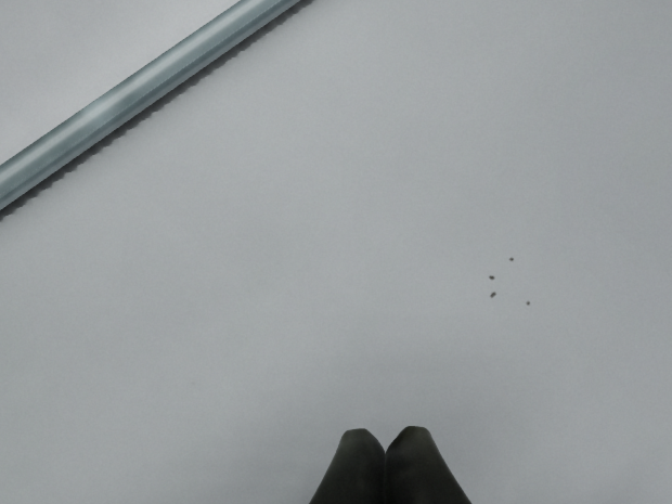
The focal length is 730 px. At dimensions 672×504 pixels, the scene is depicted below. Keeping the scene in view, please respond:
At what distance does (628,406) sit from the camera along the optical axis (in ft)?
0.878

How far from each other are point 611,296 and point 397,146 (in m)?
0.098

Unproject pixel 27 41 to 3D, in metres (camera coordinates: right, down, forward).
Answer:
(-0.097, -0.066, 0.236)

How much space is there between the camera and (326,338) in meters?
0.255

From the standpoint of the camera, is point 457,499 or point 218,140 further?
point 218,140

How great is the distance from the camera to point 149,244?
0.818ft

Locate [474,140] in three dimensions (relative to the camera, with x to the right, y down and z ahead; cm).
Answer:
(5.0, -4.1, 26.3)

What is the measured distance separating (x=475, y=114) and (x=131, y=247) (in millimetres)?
130

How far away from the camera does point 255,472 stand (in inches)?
9.91

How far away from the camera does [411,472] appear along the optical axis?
3.79 inches

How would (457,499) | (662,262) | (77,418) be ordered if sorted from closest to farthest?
1. (457,499)
2. (77,418)
3. (662,262)

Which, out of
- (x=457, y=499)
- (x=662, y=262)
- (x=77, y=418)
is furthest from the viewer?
(x=662, y=262)

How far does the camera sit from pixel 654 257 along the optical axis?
27.0cm

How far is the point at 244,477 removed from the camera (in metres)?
0.251

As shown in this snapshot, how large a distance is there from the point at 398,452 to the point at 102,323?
0.168 m

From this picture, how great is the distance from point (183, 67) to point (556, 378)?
0.171 meters

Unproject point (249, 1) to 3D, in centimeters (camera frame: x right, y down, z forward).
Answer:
(-2.8, -8.3, 24.3)

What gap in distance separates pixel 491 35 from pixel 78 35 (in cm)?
14.2

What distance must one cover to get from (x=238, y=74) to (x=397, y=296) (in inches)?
3.75

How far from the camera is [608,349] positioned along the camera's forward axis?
26.7 centimetres

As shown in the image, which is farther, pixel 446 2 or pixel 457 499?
pixel 446 2

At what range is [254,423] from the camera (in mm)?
252

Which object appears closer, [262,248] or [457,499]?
[457,499]
